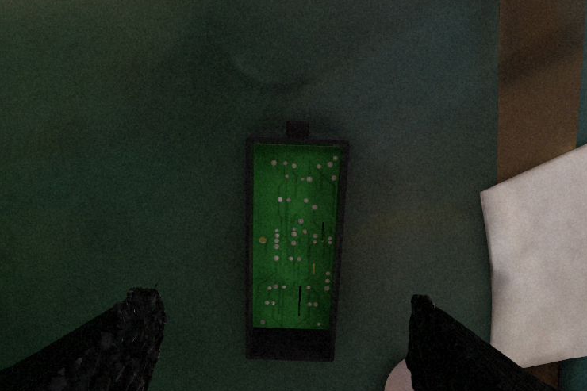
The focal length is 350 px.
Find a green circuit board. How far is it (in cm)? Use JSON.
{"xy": [291, 182], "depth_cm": 14.8}
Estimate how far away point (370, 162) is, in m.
0.181
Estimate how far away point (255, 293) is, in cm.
16.1
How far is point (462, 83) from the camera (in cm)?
17.1
